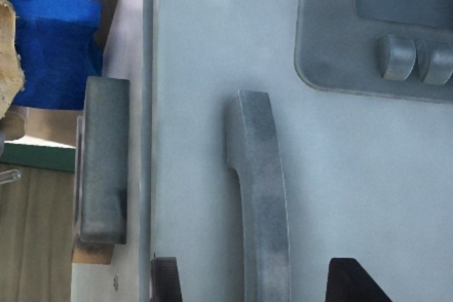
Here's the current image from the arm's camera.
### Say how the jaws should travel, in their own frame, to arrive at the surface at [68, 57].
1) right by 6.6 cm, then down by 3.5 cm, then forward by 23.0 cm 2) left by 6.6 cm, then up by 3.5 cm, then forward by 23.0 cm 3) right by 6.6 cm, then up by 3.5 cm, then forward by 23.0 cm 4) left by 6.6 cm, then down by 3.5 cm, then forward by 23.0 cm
2)

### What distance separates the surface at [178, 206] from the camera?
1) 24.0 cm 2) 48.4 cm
1)

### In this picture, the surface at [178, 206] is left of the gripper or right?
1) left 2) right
1)

